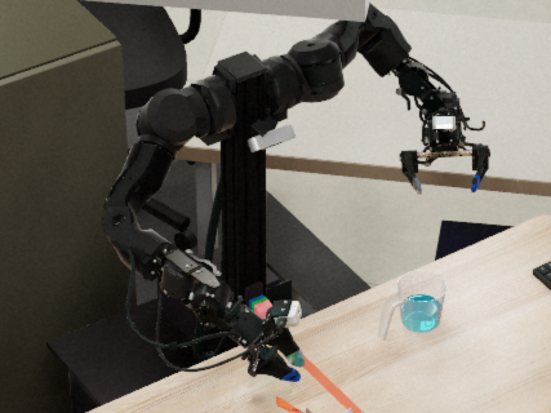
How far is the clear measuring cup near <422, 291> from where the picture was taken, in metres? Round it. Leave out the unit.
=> 4.5
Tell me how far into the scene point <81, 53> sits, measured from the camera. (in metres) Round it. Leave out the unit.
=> 4.7
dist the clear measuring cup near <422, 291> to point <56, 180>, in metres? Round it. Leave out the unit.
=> 0.8
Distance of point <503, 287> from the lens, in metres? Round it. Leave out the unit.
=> 4.5
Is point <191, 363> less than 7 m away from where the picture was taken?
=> Yes
